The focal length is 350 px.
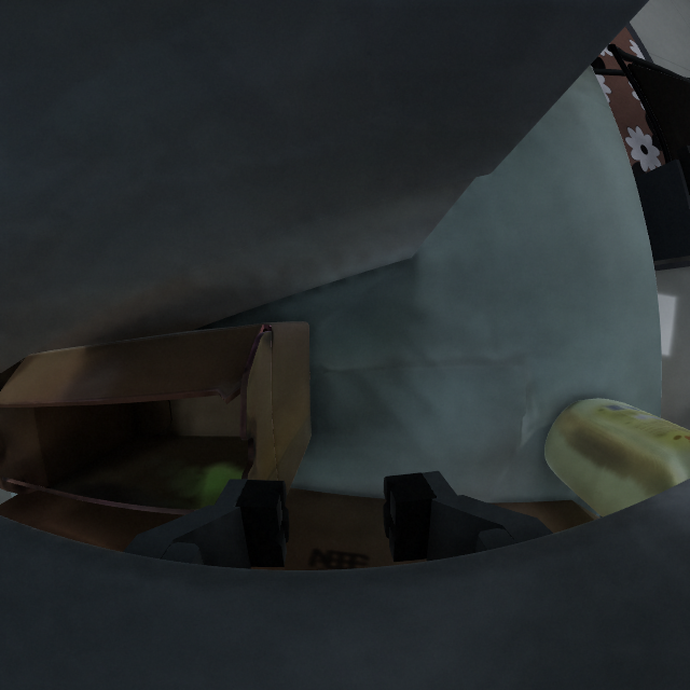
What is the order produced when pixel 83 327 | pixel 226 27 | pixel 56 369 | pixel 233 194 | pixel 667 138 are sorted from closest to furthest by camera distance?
pixel 226 27, pixel 233 194, pixel 83 327, pixel 56 369, pixel 667 138

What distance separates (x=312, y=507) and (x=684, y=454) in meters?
0.314

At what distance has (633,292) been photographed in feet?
1.007

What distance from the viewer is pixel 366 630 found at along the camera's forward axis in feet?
0.089

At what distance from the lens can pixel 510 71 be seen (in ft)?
0.130

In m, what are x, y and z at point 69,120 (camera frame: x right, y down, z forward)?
(-0.029, -0.024, 0.024)

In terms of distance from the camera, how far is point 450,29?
29mm

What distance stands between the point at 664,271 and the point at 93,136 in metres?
1.306

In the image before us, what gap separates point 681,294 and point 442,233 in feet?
3.711

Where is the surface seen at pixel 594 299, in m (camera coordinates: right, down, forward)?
(0.269, -0.049, 0.310)

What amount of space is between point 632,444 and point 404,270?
0.822ft

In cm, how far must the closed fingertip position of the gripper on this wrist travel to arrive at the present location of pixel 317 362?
23.9

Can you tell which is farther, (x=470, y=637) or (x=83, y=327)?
(x=83, y=327)

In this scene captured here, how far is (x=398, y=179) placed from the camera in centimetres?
8.2

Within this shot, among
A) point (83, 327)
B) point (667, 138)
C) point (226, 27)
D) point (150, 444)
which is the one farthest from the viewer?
point (667, 138)

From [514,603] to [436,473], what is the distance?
0.186ft

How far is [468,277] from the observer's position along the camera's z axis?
31.4 cm

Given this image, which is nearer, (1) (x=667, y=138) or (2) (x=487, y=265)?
(2) (x=487, y=265)

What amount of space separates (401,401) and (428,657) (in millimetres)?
308

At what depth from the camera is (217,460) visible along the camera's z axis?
0.888 feet

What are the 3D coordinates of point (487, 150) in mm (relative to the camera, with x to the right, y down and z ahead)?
(36, -49, 74)

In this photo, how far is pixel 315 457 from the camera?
0.334 metres

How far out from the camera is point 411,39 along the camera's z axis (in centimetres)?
3.0

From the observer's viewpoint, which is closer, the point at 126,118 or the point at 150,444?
the point at 126,118

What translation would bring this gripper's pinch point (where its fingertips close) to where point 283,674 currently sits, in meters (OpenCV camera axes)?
(-0.003, -0.013, -0.069)

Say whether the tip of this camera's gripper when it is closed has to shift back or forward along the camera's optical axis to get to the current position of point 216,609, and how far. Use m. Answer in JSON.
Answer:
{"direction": "back", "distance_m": 0.061}

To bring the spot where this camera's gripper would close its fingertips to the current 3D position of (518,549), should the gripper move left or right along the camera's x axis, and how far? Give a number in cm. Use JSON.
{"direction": "right", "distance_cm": 2.6}
